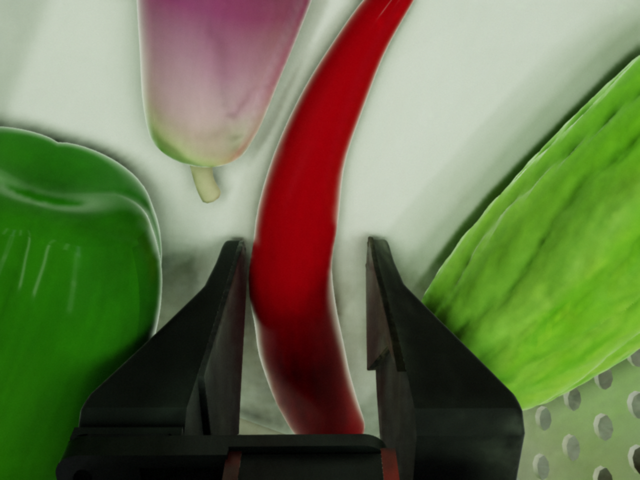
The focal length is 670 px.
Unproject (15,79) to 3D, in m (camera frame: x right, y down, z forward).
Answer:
(-0.075, -0.039, 0.166)

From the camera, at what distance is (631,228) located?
13.9cm

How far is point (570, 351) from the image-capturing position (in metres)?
0.156

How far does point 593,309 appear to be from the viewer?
0.147 metres

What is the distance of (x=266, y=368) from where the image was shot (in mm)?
201

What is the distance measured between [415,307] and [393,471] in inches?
1.97

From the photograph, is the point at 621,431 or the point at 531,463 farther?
the point at 531,463

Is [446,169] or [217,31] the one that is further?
[446,169]

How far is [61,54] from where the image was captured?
161mm

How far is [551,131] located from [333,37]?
0.204ft

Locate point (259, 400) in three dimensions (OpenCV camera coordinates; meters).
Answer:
(-0.022, 0.060, 0.250)

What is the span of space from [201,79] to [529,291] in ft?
0.280

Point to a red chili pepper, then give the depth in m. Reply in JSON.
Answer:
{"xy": [304, 381], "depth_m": 0.197}

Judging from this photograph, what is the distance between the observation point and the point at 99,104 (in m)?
0.169

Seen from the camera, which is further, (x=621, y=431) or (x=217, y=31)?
(x=621, y=431)

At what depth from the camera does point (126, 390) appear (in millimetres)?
134

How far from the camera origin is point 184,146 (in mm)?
149
